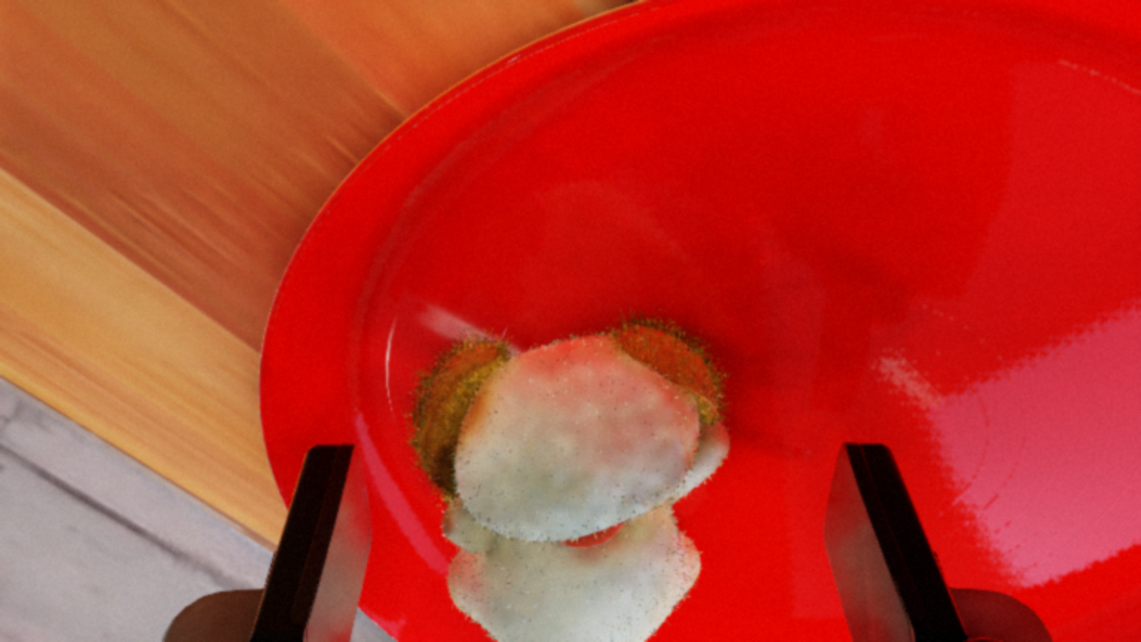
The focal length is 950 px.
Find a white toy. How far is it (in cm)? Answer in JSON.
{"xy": [600, 491], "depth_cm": 13.0}
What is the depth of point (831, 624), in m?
0.20
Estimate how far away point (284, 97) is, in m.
0.14
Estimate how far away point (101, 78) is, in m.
0.14
